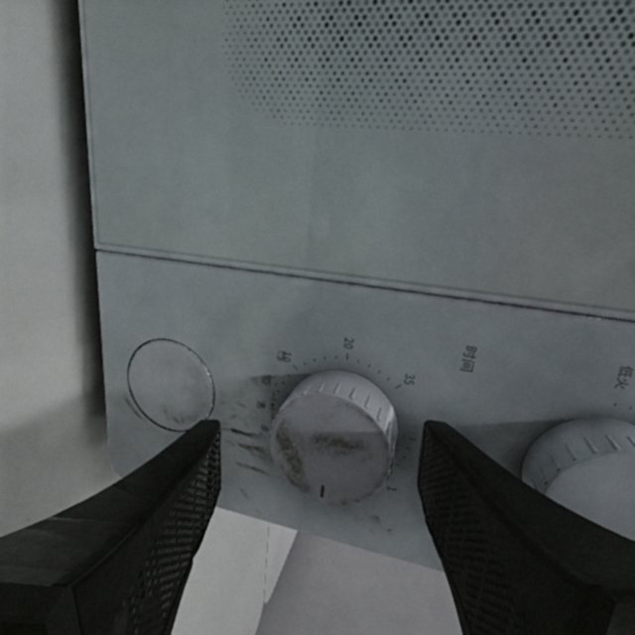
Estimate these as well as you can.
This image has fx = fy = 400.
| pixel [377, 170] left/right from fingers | 1.5 centimetres to the right |
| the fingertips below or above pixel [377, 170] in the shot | below |
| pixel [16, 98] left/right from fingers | 9.5 centimetres to the left |
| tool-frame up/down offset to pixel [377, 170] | 8.0 centimetres up |
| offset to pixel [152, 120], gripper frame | 5.4 centimetres to the left, then 9.6 centimetres up, then 3.4 centimetres forward |
